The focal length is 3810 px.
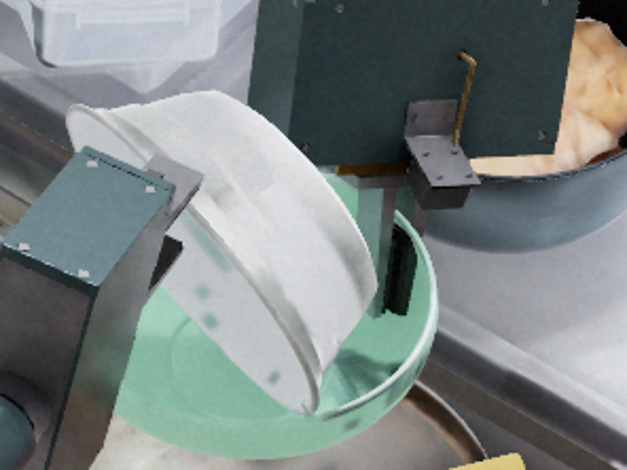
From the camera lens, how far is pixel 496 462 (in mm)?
2089

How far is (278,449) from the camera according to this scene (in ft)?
5.824

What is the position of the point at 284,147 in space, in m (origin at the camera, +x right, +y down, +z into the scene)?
(-0.013, -0.040, 1.734)

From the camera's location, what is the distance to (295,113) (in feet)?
5.841

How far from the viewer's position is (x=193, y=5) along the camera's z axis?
2153 millimetres

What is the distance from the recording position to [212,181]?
5.608 ft

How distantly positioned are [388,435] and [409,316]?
295mm

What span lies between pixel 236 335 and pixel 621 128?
0.395 m

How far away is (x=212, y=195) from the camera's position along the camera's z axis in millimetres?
1705

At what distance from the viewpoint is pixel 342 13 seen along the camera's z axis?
1.773 metres

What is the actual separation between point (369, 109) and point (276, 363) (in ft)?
0.428

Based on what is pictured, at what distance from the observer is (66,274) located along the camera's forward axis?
1519mm

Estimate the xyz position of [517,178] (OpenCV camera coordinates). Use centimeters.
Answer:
(11.1, -3.0, 207.0)

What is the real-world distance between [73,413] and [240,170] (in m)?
0.189

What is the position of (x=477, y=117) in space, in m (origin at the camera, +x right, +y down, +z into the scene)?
(0.079, -0.056, 1.830)

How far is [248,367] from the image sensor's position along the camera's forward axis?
183.1 centimetres

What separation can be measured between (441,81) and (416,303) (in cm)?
11.7
